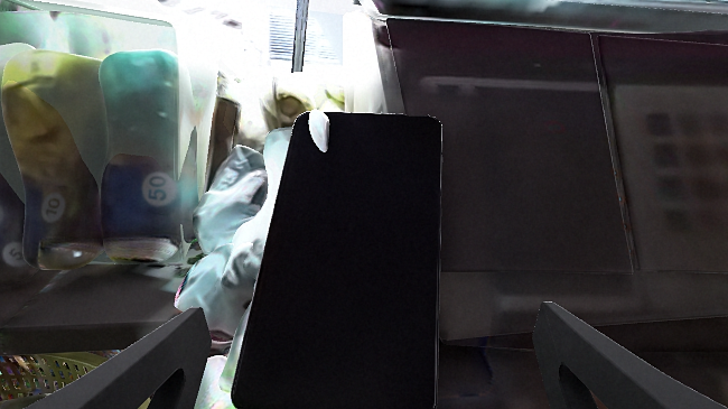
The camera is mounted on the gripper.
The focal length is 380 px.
whats the distance to the phone from the gripper fingers
[inches] Number only. -> 2.3
whats the distance to the spot at pixel (x=411, y=321) from the gripper fingers
[inches] Number only. -> 2.3
whats the distance to the spot at pixel (x=82, y=168) from the gripper fingers
[inches] Number only. -> 14.8
whats the distance to the spot at pixel (x=659, y=319) from the gripper fingers
[inches] Number only. -> 6.3
